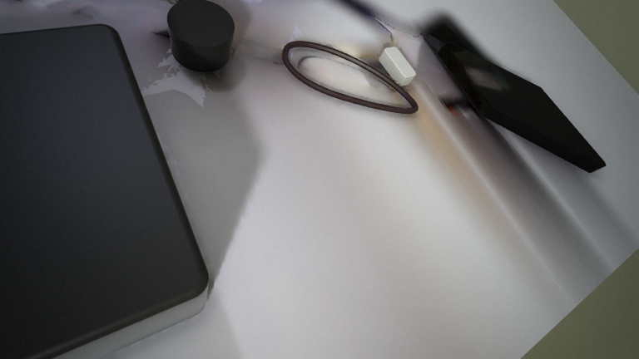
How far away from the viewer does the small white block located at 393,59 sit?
30.2 centimetres
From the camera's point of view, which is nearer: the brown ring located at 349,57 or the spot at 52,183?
The spot at 52,183
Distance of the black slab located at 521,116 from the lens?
31.3 centimetres
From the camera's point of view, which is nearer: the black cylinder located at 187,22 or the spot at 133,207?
The spot at 133,207
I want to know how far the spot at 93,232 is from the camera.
13.9 centimetres
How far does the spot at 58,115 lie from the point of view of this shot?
15.4 centimetres
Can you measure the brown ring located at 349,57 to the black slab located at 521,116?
15.1 centimetres
